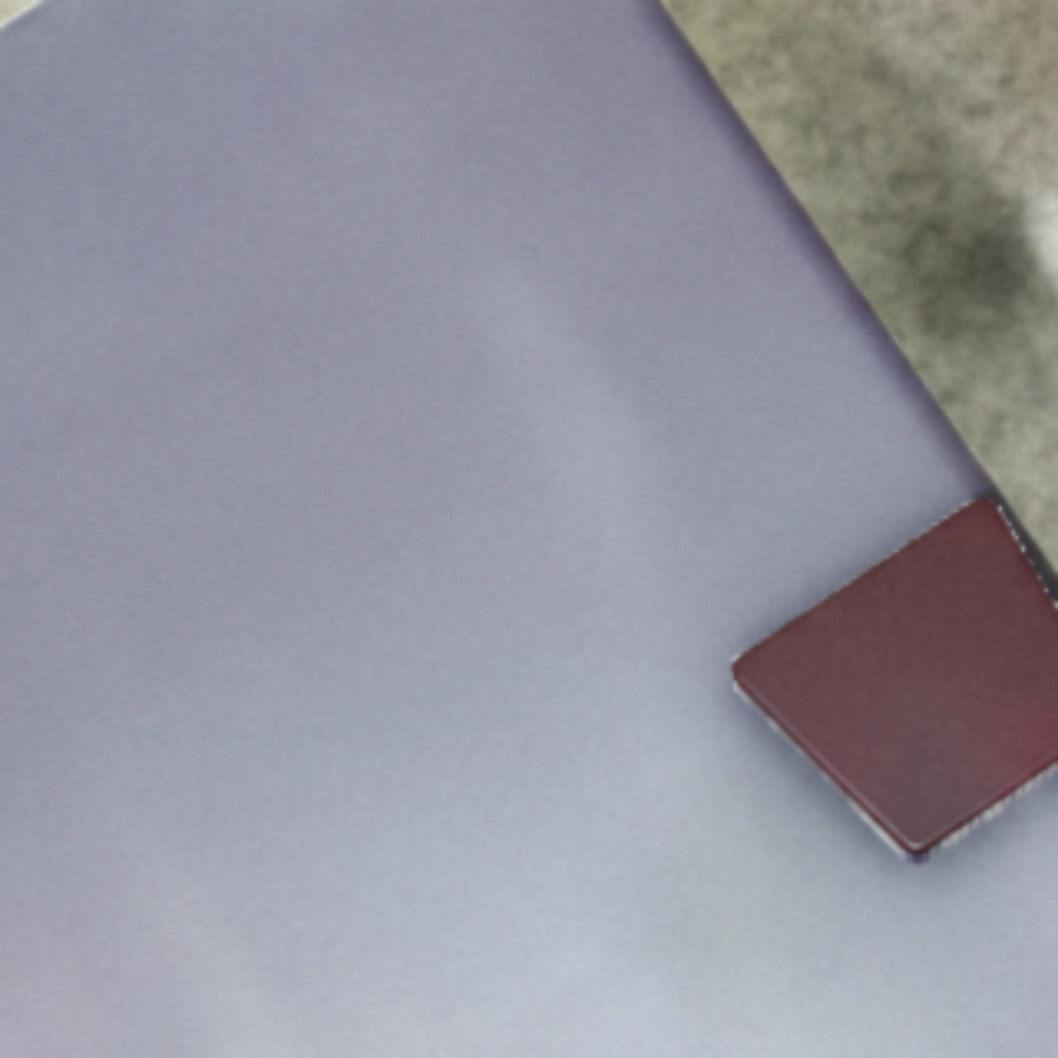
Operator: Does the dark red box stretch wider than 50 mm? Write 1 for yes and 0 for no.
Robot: 1
